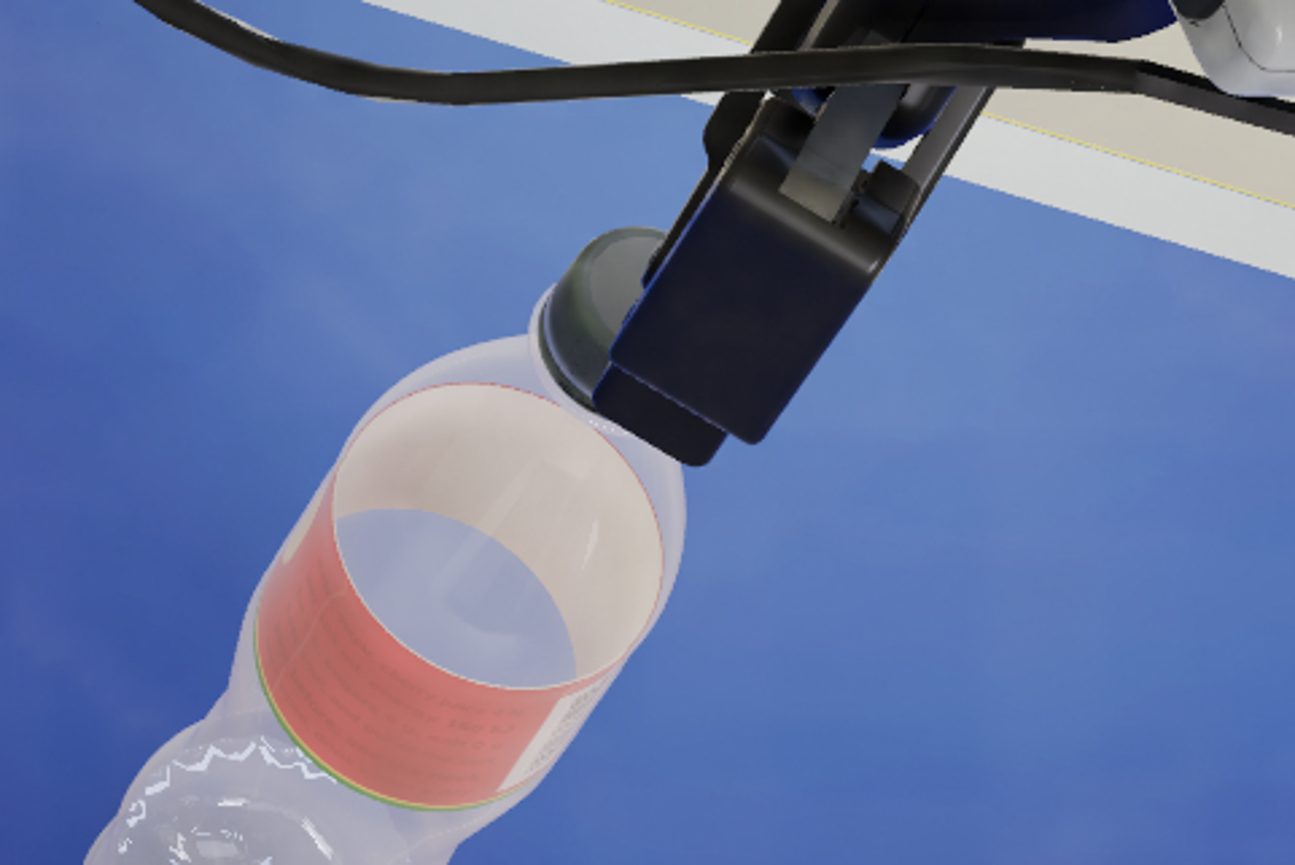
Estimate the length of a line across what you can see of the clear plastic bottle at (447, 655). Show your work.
True span ≈ 6.2 cm
Endpoints: (278, 549), (573, 735)
Span in the image = √((573 - 278)² + (735 - 549)²) = 349 px
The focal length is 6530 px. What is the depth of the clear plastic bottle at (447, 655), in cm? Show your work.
Distance = focal length × true span / span in the image = 6530 × 6.2 / 349 = 116.0 cm
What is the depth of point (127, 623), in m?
1.302
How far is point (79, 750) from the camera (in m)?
1.282
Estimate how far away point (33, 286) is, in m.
1.337
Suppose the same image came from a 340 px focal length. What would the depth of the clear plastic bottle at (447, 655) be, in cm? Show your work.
Distance = focal length × true span / span in the image = 340 × 6.2 / 349 = 6.0 cm
